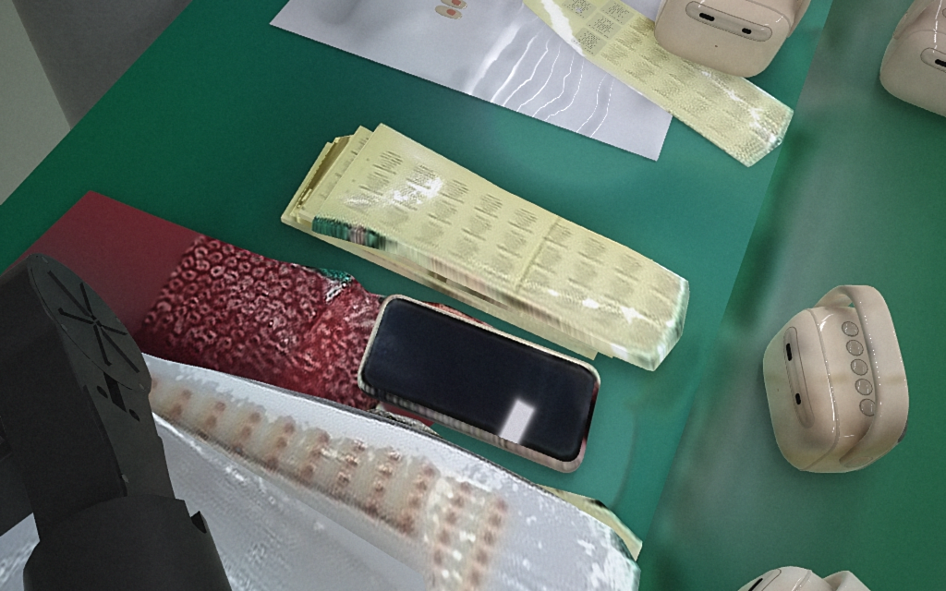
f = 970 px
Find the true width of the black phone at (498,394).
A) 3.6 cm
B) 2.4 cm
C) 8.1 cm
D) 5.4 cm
C

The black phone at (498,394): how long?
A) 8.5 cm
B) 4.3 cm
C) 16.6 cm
C

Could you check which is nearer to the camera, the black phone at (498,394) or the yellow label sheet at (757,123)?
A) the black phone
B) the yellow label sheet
A

